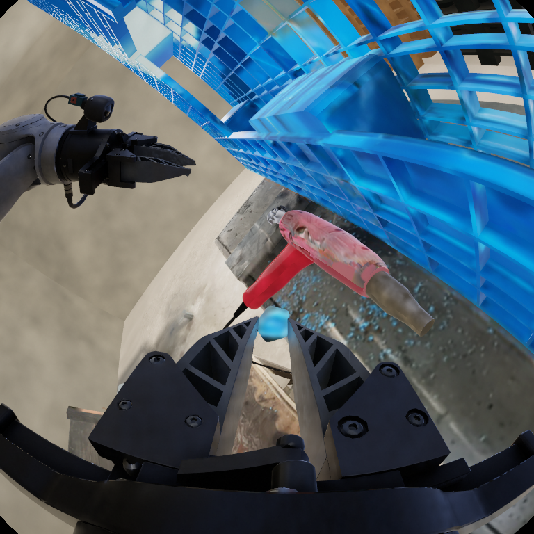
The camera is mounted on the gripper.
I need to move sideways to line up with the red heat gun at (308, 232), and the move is 0.05 m right.
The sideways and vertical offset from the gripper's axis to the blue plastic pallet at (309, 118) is 0.03 m right and 0.13 m up.
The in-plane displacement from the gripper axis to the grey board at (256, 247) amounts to 0.04 m left and 0.05 m down.
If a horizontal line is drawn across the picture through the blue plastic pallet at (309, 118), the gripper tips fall below it.
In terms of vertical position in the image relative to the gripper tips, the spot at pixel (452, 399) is further down.
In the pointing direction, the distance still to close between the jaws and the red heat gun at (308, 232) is 0.24 m.
